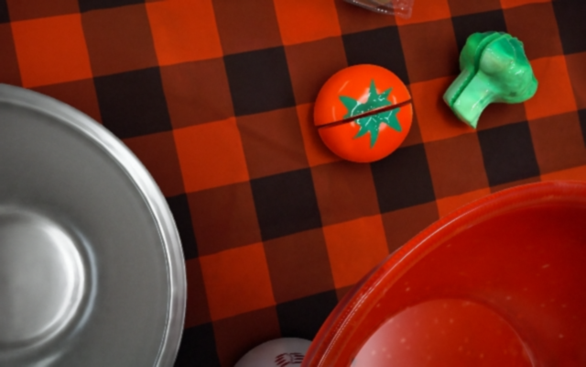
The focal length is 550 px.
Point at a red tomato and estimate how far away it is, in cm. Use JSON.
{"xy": [355, 139], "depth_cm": 32.5}
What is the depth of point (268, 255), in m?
0.351
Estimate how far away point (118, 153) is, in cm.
26.5
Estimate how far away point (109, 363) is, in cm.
30.2
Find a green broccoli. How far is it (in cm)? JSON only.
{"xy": [513, 85], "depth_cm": 33.9}
